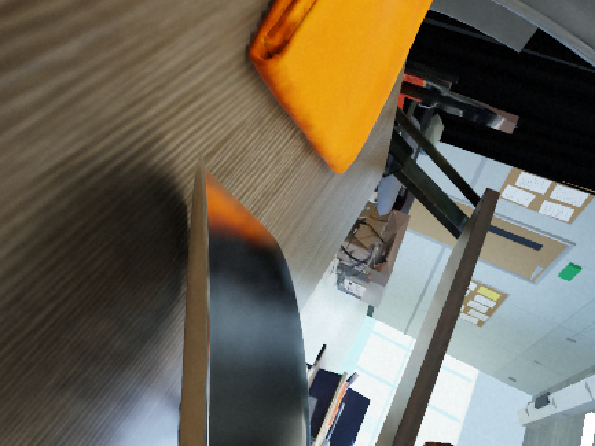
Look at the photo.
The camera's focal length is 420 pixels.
> Depth to the orange cloth at pixel (334, 84), please. Report lengths in cm. Roughly is fine.
21 cm
> Of the two, pixel (166, 2) and pixel (316, 277), which is closest to the camera?
pixel (166, 2)
> Tell me: pixel (202, 2) or the steel frying pan at pixel (228, 397), which is nearer the camera?
the steel frying pan at pixel (228, 397)
> Compute the depth of pixel (320, 28) in camera coordinates. Report lengths in cm. Roughly is fine.
17 cm
> Which is nearest the camera out of pixel (105, 43) and pixel (162, 78)?
pixel (105, 43)
> Report the depth value at pixel (184, 187). Report lengths in cm. Roughly is fine.
16 cm
